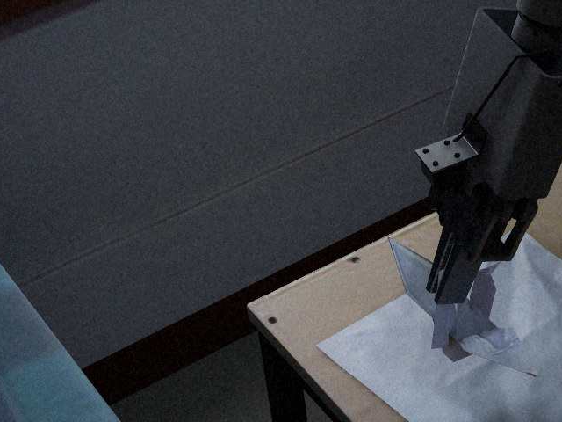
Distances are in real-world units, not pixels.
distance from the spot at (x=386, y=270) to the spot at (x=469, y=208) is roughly 25.3 cm
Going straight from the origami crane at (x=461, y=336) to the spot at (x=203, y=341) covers 106.3 cm.
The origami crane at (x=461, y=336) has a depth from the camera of 101.6 cm.
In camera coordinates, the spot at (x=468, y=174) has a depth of 93.6 cm.
